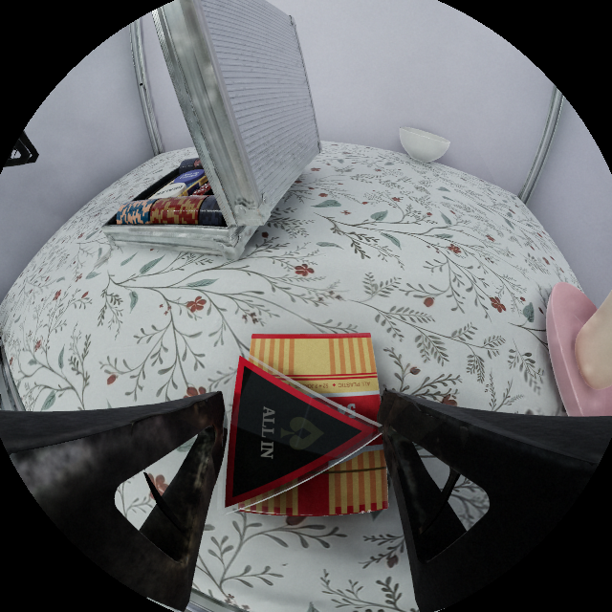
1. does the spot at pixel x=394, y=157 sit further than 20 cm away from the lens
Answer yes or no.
yes
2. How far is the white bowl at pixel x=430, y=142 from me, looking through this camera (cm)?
33 cm
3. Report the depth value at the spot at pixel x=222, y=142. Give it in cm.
11 cm
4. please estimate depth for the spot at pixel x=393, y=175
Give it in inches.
13 in
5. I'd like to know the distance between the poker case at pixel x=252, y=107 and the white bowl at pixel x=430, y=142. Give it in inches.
16 in
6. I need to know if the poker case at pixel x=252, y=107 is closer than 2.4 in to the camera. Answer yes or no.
no
